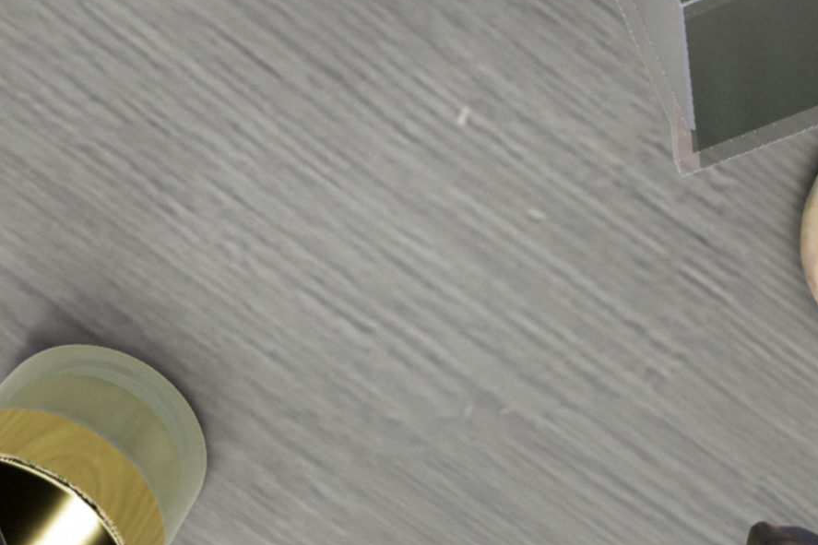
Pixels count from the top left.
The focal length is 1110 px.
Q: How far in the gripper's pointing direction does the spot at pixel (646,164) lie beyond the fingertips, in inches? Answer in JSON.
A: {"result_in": 4.2}
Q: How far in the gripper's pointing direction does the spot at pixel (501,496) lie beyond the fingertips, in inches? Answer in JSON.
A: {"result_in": 3.7}
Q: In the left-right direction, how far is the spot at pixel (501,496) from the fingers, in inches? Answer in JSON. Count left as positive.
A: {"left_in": -1.0}
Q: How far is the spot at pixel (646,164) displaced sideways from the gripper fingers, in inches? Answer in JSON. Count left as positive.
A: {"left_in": -2.0}
